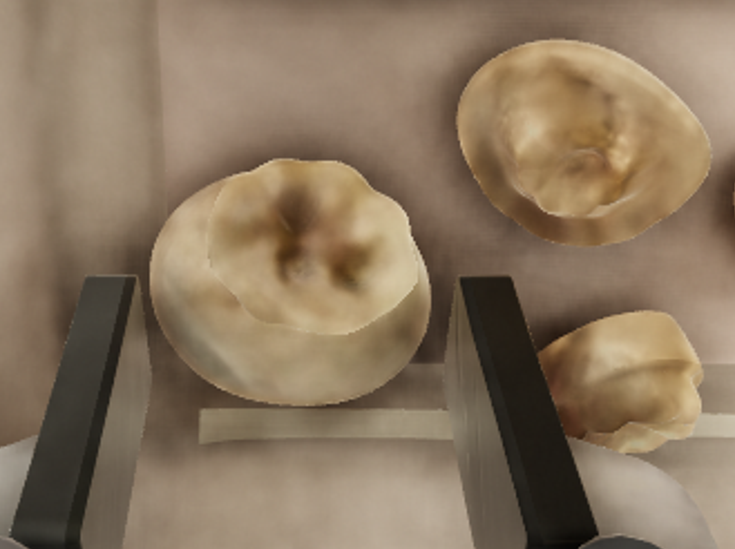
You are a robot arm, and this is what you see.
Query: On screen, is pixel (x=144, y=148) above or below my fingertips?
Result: Above.
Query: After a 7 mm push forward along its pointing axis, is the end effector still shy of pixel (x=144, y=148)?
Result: Yes.
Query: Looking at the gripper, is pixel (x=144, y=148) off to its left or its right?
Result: left
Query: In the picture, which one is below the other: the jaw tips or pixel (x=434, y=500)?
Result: Pixel (x=434, y=500).
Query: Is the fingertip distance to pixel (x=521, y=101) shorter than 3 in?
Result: Yes.
